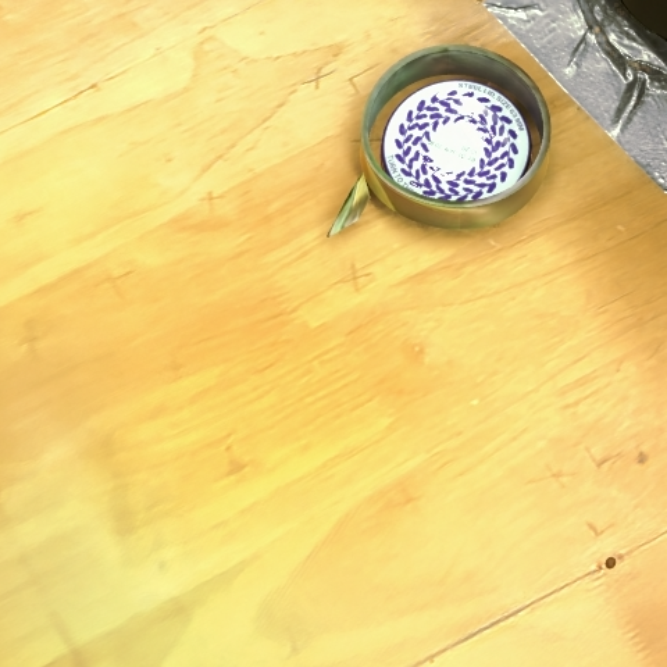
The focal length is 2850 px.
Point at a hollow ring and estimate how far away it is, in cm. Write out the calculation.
Position in the image: (402, 70)
Opposite edges: (360, 142), (551, 131)
Size in the image = sqrt((551 - 360)^2 + (142 - 131)^2) = 191 px
Real size: about 8.2 cm
Depth = focal length * real size / size in the image = 2850 * 8.2 / 191 = 122.4 cm
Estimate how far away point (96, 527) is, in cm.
119.8
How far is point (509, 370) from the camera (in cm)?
120.9
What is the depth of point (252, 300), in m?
1.230
